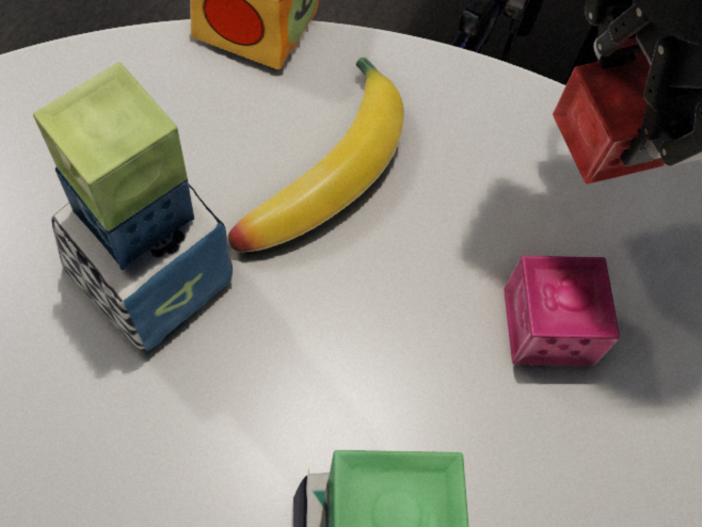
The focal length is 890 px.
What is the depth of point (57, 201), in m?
0.635
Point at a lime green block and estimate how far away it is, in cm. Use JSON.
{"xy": [93, 146], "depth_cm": 44.6}
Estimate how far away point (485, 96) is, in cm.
68.8
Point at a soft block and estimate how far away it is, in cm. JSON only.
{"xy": [172, 283], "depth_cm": 53.5}
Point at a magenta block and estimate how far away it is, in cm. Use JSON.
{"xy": [570, 333], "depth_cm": 53.3}
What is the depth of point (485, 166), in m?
0.655
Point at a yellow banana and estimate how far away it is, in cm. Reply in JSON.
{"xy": [290, 218], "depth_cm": 59.8}
